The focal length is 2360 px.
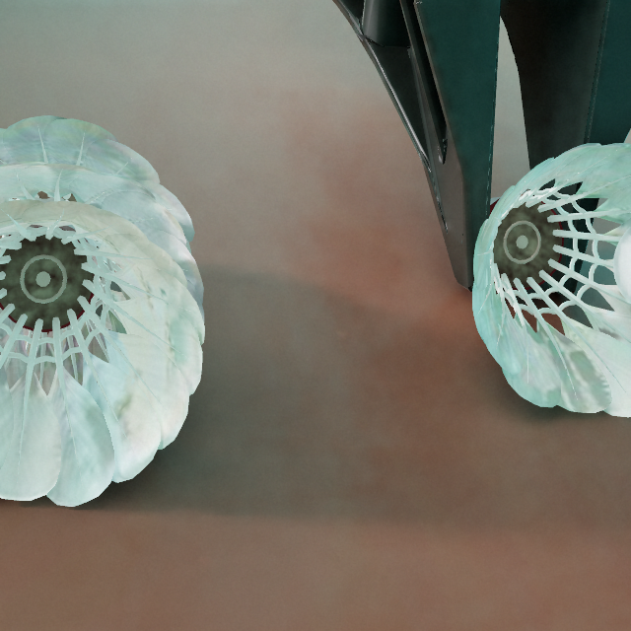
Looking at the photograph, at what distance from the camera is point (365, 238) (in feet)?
1.996

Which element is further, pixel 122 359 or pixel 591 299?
pixel 591 299

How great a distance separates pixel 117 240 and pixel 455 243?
0.134 metres

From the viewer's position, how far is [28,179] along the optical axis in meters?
0.494

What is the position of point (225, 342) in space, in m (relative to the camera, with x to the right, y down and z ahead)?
(-0.021, 0.006, 0.549)

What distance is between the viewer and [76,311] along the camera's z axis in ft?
1.687

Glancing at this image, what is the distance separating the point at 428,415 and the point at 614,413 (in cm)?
4.5

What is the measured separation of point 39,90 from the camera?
0.666 m

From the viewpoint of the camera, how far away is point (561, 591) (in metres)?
0.475

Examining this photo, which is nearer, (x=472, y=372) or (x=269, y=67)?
(x=472, y=372)

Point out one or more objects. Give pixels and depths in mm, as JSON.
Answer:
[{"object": "shuttlecock", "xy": [518, 223], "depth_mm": 582}]

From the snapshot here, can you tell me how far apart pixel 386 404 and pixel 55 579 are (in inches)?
4.18

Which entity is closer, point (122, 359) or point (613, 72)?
point (122, 359)

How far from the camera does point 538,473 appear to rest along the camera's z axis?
1.689ft

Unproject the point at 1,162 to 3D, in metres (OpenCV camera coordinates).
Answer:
(-0.069, -0.034, 0.517)

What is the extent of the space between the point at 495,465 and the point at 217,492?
65 mm

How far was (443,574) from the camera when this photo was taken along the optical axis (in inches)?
18.71

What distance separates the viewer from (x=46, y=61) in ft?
2.248
